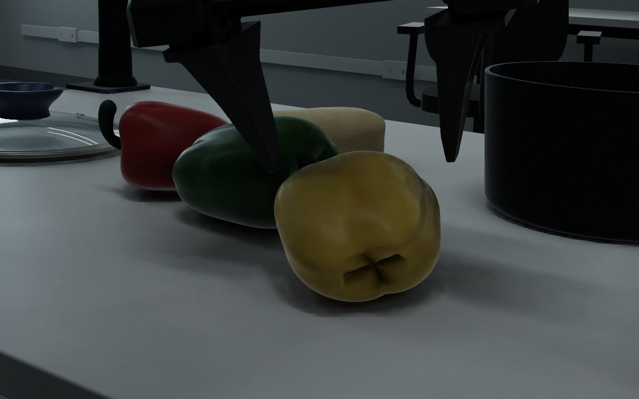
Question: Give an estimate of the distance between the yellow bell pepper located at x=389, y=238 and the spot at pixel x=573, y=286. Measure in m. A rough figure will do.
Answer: approximately 0.11m

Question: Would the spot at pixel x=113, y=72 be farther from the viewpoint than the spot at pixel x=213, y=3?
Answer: yes

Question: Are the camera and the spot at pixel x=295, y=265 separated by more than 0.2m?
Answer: yes

